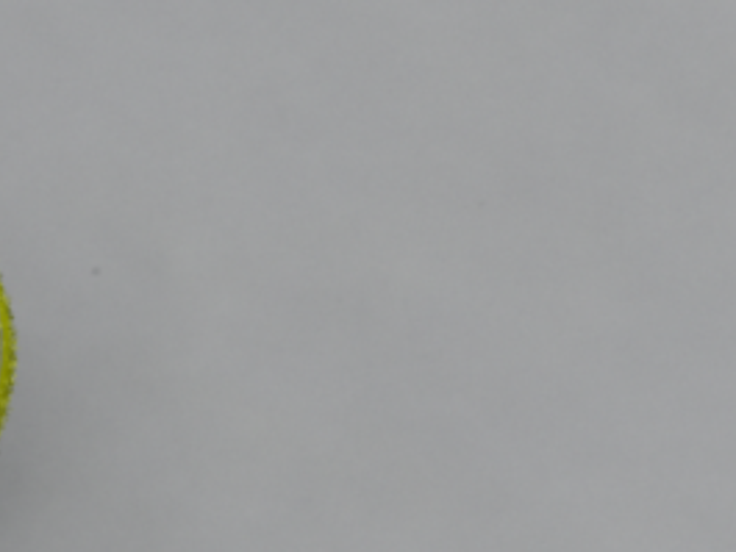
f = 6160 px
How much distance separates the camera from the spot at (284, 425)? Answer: 41.3in from the camera.
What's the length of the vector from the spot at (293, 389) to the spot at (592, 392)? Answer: Around 2.0in.
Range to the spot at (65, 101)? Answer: Roughly 44.1in from the viewpoint.
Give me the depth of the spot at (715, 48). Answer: Estimated at 43.6in.
